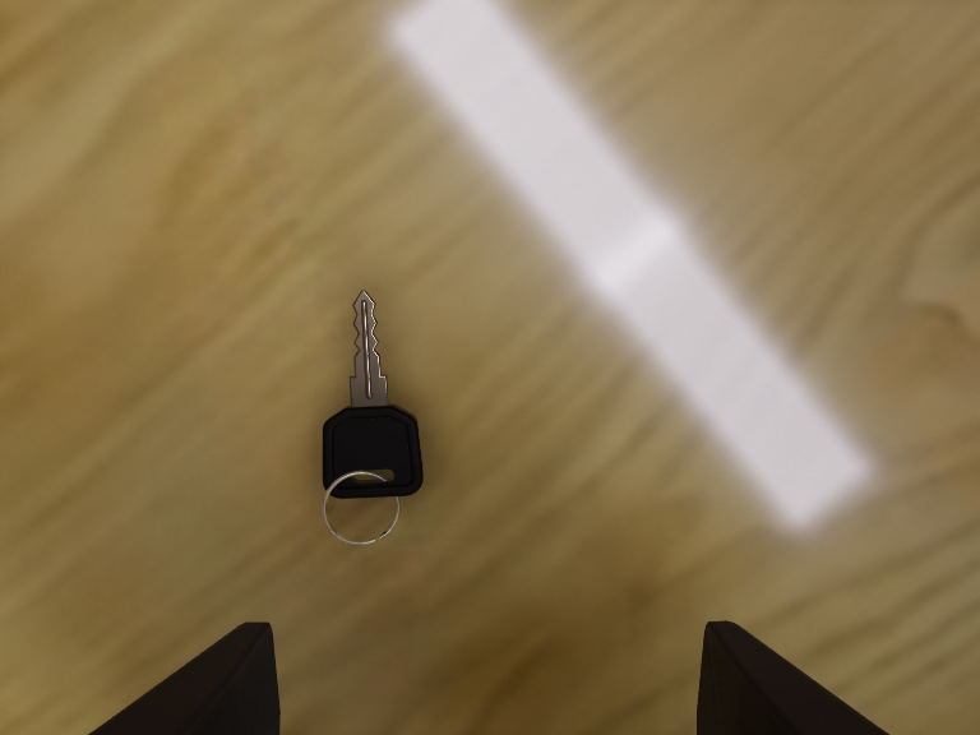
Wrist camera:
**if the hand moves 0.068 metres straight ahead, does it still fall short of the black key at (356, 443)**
Yep

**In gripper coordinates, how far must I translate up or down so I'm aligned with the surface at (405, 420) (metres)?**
Down by 0.031 metres

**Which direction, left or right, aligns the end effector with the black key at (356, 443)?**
Left

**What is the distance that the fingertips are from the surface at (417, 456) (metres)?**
0.123 metres

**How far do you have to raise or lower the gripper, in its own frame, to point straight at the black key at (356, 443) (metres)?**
Down by 0.036 metres

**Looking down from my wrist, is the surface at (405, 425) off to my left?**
Yep

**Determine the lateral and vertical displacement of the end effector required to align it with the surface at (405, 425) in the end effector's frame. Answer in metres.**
Left by 0.018 metres, then down by 0.032 metres

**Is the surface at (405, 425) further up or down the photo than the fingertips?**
Up

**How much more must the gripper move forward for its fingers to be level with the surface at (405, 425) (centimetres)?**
11.8 centimetres

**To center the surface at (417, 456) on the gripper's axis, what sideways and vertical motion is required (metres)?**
Left by 0.015 metres, then down by 0.038 metres

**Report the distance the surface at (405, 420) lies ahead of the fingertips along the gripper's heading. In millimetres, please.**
118 millimetres

